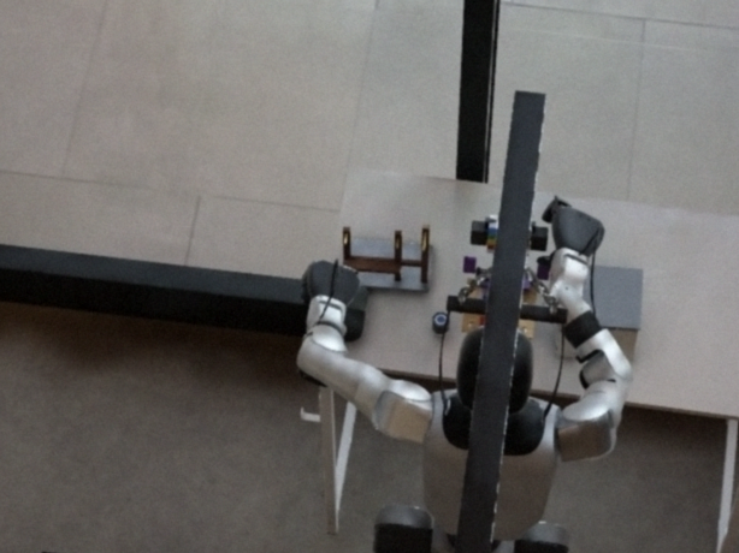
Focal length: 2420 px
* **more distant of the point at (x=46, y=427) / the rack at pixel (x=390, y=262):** point at (x=46, y=427)
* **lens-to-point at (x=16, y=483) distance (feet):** 15.9
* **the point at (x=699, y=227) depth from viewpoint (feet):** 14.0
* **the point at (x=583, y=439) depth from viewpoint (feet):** 12.0
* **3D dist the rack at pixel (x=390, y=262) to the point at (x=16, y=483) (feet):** 3.6
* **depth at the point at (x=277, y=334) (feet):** 16.5
